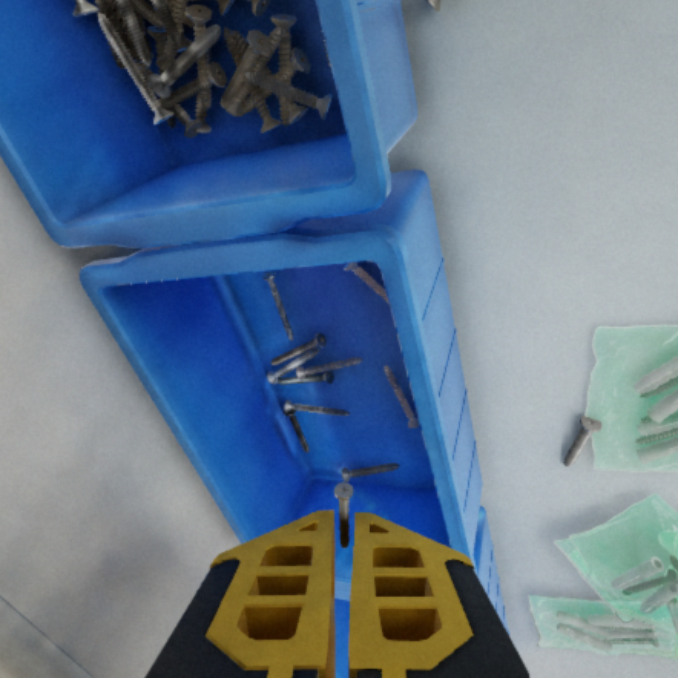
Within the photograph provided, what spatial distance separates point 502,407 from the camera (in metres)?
0.197

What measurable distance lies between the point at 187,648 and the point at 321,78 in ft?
0.454

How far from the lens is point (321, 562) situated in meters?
0.107

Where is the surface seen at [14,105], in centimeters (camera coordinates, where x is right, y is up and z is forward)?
(-8.0, 5.7, 12.9)

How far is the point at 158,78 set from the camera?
0.149m

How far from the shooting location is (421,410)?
13.4cm

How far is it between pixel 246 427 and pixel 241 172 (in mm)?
108

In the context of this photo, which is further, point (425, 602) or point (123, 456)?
point (123, 456)

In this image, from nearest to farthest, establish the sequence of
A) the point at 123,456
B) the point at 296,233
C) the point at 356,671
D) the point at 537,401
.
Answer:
the point at 356,671, the point at 296,233, the point at 123,456, the point at 537,401

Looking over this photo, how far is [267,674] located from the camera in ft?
0.244

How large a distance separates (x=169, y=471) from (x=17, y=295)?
79 millimetres

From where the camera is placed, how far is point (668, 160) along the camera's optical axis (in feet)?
0.432

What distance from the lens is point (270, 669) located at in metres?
0.075

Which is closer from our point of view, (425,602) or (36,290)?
(425,602)

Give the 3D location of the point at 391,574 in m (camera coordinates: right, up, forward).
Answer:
(0.011, -0.048, 0.102)

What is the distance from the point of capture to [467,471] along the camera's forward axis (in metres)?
0.190

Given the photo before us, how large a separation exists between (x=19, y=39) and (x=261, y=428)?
151 millimetres
